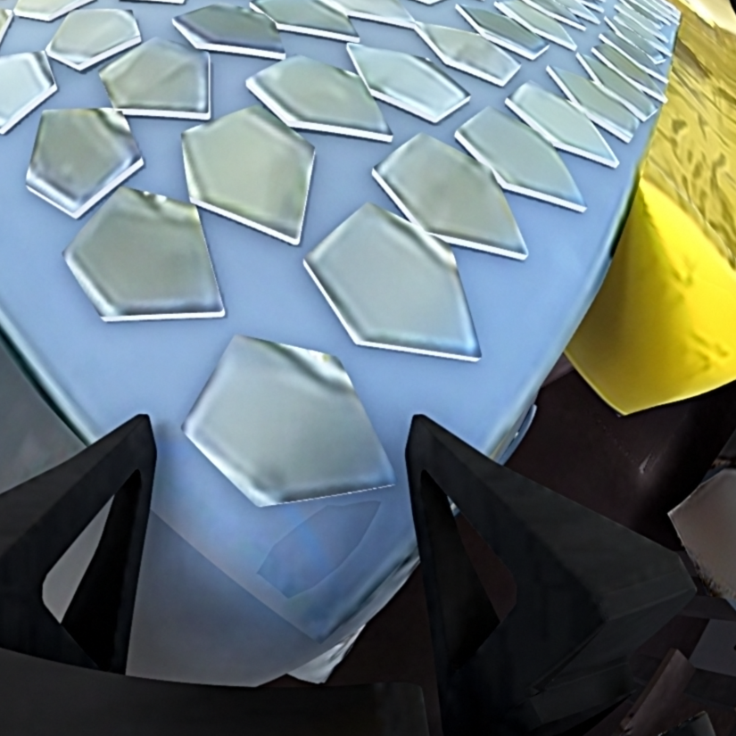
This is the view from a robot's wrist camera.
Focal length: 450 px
(1) what depth is the spot at pixel column 49, row 49 at
In centimeters, please.
Solution: 12.8cm
(2) For the spot at pixel column 655, row 62 and the spot at pixel column 410, row 440, which is farther from the camera?
Solution: The spot at pixel column 655, row 62
(3) Say how much deeper the spot at pixel column 494, row 6 sits than the spot at pixel column 476, row 472. In centimeters, please.
Solution: 13.9cm
(4) please estimate depth for the spot at pixel column 434, row 458
In centimeters, please.
Solution: 9.9cm
(5) Need depth of the spot at pixel column 8, row 210 from the camera. In centimeters, please.
Solution: 11.9cm
